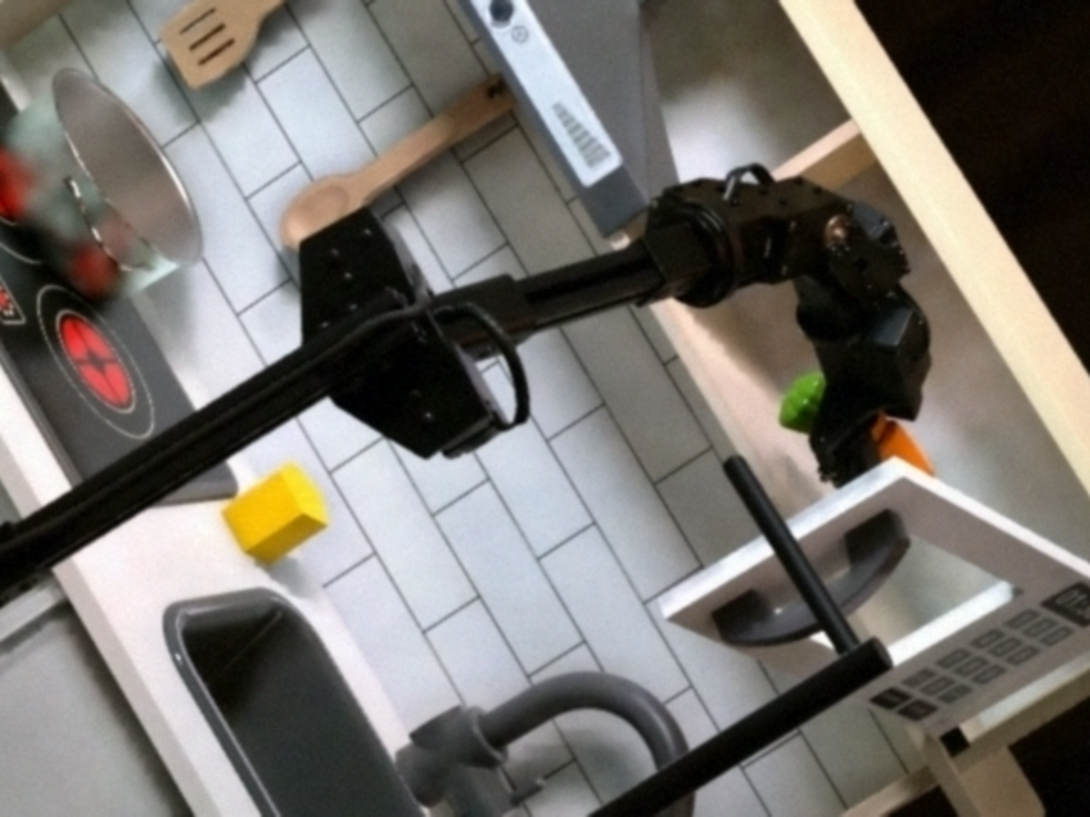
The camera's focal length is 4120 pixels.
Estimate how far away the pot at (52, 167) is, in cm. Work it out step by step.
Physical size ≈ 10.9 cm
Opposite edges: (33, 102), (153, 281)
Size in the image = √((153 − 33)² + (281 − 102)²) = 216 px
Distance = focal length × physical size ÷ size in the image = 4120 × 10.9 ÷ 216 = 207.9 cm
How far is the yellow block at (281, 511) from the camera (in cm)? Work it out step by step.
Physical size ≈ 5.2 cm
Opposite edges: (236, 541), (317, 488)
Size in the image = √((317 − 236)² + (541 − 488)²) = 97 px
Distance = focal length × physical size ÷ size in the image = 4120 × 5.2 ÷ 97 = 220.9 cm
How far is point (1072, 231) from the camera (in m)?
2.81
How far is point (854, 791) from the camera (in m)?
2.08
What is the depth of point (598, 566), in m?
2.12
